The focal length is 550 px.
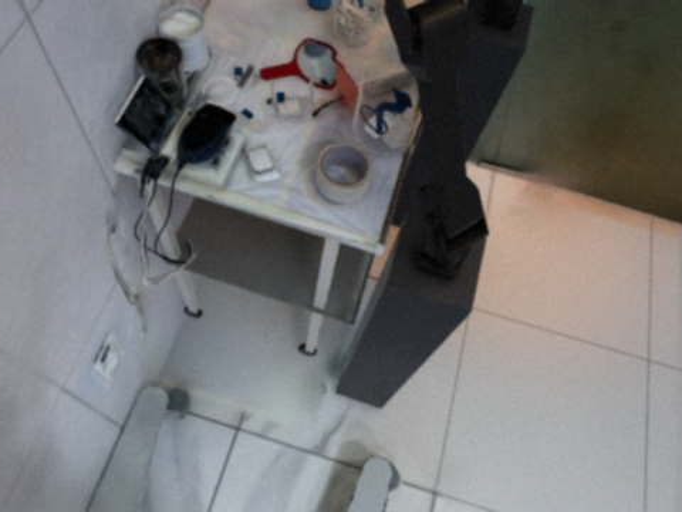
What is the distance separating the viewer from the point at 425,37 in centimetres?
61.5

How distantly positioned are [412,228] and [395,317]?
167mm

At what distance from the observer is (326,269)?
42.03 inches

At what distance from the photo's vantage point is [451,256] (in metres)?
0.80

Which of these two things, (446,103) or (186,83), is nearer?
(446,103)

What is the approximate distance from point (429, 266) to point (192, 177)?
16.45 inches

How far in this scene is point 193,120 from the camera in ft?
2.96

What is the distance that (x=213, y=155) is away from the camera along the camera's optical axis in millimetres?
911

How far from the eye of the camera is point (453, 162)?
2.411 feet

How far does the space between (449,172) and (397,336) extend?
413 mm

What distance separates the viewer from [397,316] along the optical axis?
0.97 m

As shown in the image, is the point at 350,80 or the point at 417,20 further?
the point at 350,80

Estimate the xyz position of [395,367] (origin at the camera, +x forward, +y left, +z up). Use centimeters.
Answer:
(122.0, -12.1, -24.7)

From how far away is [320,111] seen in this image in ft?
3.25

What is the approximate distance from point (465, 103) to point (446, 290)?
606mm

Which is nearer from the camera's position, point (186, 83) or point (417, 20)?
point (417, 20)

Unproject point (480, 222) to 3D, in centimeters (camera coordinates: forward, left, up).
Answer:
(81.5, -20.5, 4.9)
